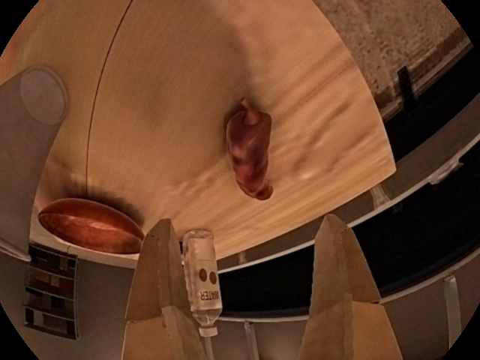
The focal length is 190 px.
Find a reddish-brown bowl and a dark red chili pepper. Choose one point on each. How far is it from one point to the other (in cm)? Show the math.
Reddish-brown bowl: pixel (55, 218), depth ≈ 21.3 cm
Dark red chili pepper: pixel (249, 149), depth ≈ 13.9 cm
Gap in the image plane ≈ 35.7 cm
Depth gap = 21.3 − 13.9 = 7.4 cm
Total distance = √(gap in the image plane² + depth gap²) = √(35.7² + 7.4²) = 36.5 cm
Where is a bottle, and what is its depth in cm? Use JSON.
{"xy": [199, 247], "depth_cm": 34.3}
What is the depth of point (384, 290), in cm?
55.2
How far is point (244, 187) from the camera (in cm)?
19.8
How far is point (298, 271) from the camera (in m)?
0.951
